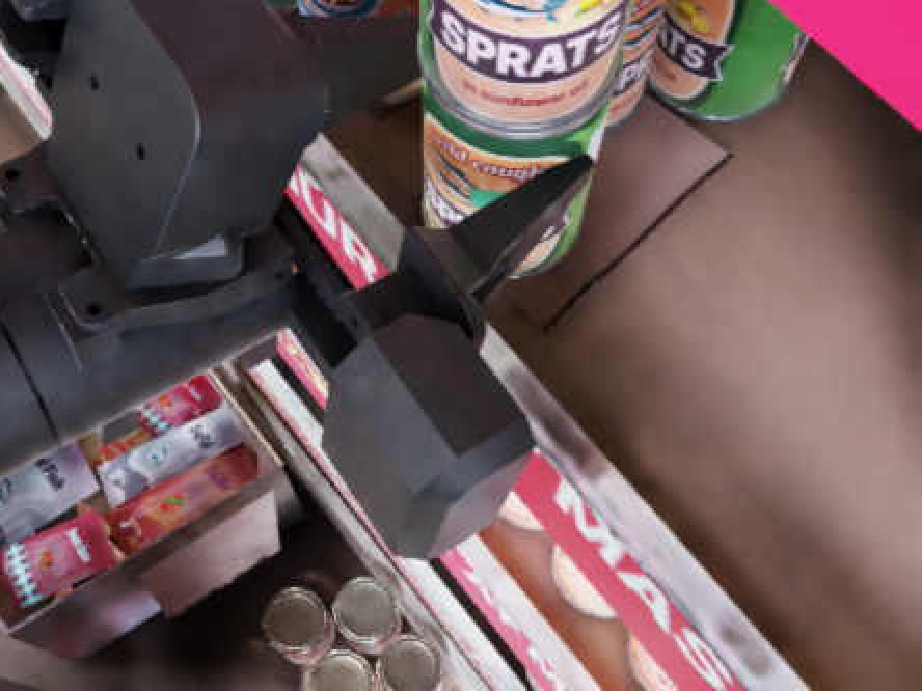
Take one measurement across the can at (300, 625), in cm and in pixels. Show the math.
Physical size ≈ 6.3 cm
Endpoints: (277, 649), (323, 603)
Size in the image = √((323 - 277)² + (649 - 603)²) = 65 px
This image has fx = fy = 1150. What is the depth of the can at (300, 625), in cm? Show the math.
Depth = focal length × physical size / size in the image = 1150 × 6.3 / 65 = 111.5 cm
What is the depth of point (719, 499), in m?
0.343
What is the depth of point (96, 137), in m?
0.239
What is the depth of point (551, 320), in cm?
36.6
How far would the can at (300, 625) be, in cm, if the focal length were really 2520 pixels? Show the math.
Depth = focal length × physical size / size in the image = 2520 × 6.3 / 65 = 244.2 cm
